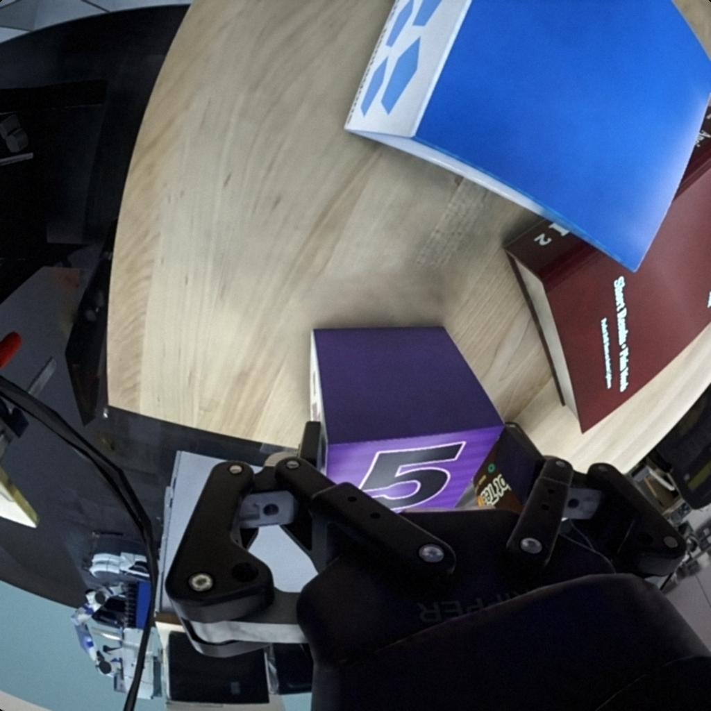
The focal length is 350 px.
Q: Along the viewing direction, how far away is the point at x=353, y=587, in cm? Number only.
A: 6.4
Q: Estimate the distance between the camera and the point at x=173, y=222. I need it in cm. Number only.
A: 14.0
Q: what depth is the point at x=439, y=35 at
I need it in cm. Number only.
A: 4.9
Q: So how far is the point at x=60, y=279 from the point at x=5, y=371, in cm? Number only.
A: 71.4
